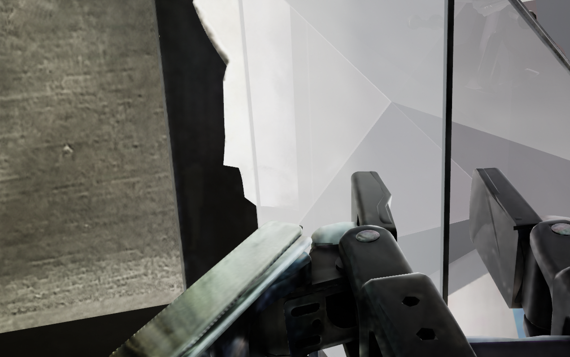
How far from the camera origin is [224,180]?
0.68m

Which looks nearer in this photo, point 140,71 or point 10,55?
point 10,55

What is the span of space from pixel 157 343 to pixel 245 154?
0.53m

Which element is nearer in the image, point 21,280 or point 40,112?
point 40,112

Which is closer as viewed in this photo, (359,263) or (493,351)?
(493,351)

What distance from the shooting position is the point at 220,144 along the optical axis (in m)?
0.66

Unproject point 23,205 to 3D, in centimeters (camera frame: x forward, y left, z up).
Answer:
(72.1, 31.3, -3.2)

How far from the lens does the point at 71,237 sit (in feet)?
2.47

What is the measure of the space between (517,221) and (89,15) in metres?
0.65

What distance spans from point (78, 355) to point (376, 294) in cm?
58.4

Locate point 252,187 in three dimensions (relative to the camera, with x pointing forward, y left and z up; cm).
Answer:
(67.4, 3.7, -1.0)

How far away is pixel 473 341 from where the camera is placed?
99 mm

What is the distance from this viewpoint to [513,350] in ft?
0.31

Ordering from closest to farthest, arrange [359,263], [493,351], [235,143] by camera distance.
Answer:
[493,351] → [359,263] → [235,143]

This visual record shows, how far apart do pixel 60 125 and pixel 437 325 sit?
688mm

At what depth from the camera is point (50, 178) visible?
72.3 centimetres

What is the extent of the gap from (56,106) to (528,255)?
0.66 metres

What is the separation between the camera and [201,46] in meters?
0.63

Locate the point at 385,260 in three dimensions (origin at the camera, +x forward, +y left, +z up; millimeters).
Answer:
(117, -20, -16)

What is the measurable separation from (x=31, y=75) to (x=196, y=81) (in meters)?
0.20

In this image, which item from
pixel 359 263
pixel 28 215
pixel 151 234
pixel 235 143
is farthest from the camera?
pixel 151 234

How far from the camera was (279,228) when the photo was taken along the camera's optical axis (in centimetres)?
12.3

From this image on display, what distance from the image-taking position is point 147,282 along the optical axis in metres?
0.81
